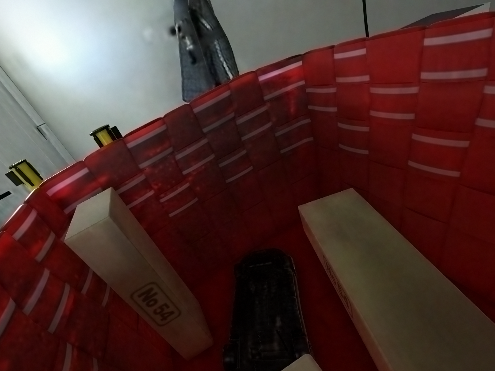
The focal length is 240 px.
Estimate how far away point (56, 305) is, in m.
0.068
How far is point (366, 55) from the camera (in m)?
0.085
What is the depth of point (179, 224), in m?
0.123
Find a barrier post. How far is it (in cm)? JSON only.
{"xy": [18, 172], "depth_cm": 96.5}
